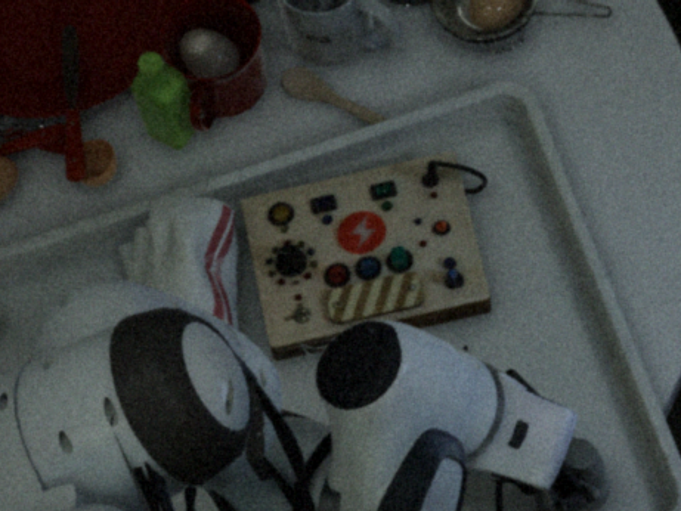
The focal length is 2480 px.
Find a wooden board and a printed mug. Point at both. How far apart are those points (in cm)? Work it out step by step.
Wooden board: pixel (315, 291), depth ≈ 215.0 cm
Printed mug: pixel (324, 40), depth ≈ 223.6 cm
Offset across the image ≈ 22.6 cm
Depth offset = 223.6 − 215.0 = 8.6 cm
Straight-line distance = √(offset across the image² + depth offset²) = √(22.6² + 8.6²) = 24.2 cm
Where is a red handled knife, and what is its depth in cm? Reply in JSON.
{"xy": [71, 155], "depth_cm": 222.0}
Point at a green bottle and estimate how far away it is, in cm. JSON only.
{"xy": [166, 115], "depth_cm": 219.5}
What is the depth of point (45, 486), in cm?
140.4
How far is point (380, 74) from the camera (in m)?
2.276
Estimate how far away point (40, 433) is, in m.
1.399
